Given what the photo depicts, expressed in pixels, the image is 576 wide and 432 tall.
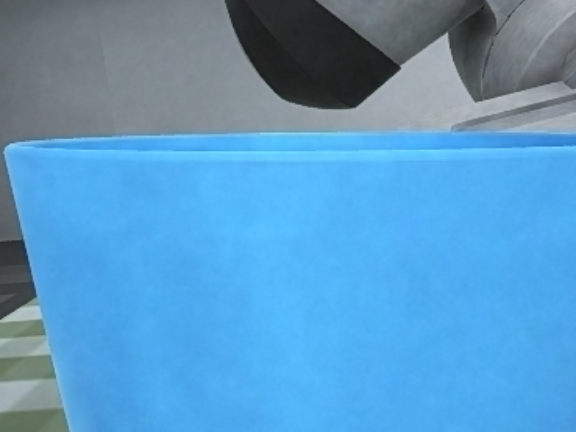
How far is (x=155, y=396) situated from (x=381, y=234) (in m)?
0.022

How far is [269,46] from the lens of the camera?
0.794 feet

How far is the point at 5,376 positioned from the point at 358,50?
27.9 cm

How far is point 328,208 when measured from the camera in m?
0.033

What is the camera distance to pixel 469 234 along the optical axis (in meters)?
0.033

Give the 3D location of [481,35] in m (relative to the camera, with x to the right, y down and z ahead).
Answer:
(0.097, -0.090, 0.253)

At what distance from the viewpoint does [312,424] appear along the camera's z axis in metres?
0.037

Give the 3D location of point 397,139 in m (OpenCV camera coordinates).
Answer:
(0.022, -0.015, 0.101)

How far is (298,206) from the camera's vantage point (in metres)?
0.033

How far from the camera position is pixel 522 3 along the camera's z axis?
0.216 m

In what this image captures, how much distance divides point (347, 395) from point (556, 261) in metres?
0.017

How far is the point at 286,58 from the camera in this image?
9.51 inches

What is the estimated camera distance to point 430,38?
252mm

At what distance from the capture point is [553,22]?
18.2 cm

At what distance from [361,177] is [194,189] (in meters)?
0.011

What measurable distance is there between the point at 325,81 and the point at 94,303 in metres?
0.220

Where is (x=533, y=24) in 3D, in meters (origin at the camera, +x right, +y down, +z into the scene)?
(0.095, -0.074, 0.195)
